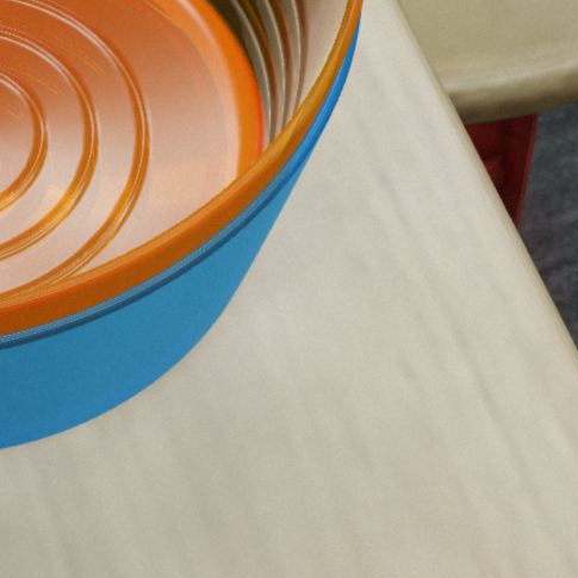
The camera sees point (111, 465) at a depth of 275 mm.
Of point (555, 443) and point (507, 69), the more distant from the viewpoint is point (507, 69).
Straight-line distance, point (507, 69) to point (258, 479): 451 mm.
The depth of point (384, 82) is 312 mm.
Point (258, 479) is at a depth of 274 mm.
